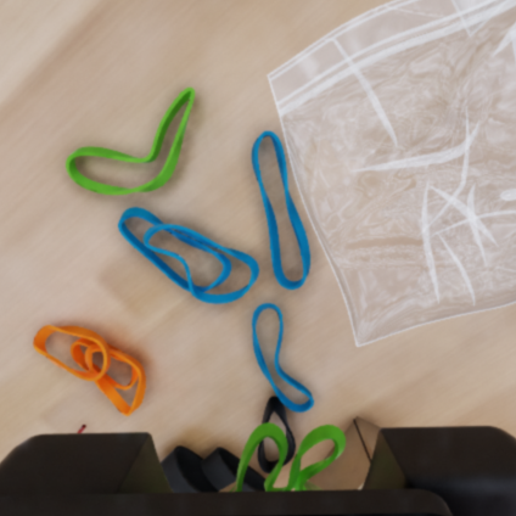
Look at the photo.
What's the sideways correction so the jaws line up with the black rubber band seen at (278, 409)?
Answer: Looks like 0.5 centimeters right.
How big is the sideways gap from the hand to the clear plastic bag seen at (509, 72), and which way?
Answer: That's 9.8 centimeters right.
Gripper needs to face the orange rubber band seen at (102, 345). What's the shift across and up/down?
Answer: The move is 9.4 centimeters left and 4.1 centimeters up.
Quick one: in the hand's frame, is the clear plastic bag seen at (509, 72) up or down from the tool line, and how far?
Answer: For the arm to point straight at the clear plastic bag seen at (509, 72), its up/down shift in the gripper's own frame is 16.9 centimeters up.
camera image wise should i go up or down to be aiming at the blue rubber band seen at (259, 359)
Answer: Camera frame says up.
